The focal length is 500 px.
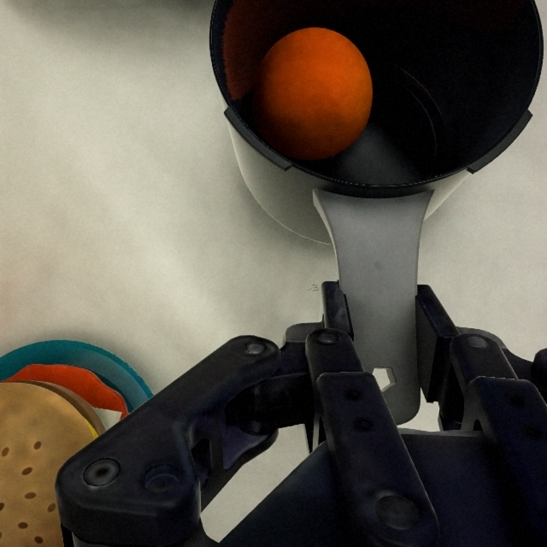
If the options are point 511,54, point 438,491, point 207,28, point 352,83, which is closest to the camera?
point 438,491

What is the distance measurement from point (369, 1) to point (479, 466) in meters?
0.21

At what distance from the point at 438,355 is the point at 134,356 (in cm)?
15.0

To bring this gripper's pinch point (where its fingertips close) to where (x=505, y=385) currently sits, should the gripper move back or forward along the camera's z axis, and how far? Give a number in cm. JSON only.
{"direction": "back", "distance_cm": 7.1}

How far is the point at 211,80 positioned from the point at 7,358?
0.555 feet

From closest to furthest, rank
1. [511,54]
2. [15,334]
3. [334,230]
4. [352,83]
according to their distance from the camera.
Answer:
[334,230], [511,54], [352,83], [15,334]

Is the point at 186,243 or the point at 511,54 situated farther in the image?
the point at 186,243

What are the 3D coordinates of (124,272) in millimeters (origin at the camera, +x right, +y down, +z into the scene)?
(-72, -1, 243)

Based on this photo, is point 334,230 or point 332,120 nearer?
point 334,230

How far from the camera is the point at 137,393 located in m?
0.22

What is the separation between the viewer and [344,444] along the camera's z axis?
8.3 cm

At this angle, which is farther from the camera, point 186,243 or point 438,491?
point 186,243

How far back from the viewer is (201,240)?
24.6 centimetres

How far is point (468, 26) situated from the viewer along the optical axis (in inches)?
8.16

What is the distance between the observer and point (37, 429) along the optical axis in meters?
0.17

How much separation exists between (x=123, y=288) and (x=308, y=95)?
0.405 ft

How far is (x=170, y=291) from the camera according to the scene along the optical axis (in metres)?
0.24

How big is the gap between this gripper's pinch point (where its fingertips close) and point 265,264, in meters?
0.08

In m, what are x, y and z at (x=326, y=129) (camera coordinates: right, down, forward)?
(0.023, -0.062, 0.217)

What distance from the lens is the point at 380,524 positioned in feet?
0.23

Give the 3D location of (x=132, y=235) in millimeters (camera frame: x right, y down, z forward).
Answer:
(-70, -19, 247)

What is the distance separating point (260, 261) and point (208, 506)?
0.372ft

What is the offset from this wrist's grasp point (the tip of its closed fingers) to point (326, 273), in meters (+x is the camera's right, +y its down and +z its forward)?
(-0.008, -0.012, 0.072)

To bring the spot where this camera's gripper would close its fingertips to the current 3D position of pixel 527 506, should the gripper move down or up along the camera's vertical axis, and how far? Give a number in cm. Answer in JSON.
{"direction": "down", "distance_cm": 2.2}

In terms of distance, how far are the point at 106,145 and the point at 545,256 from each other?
22.6cm

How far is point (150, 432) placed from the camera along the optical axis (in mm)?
91

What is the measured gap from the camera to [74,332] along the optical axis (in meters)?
0.24
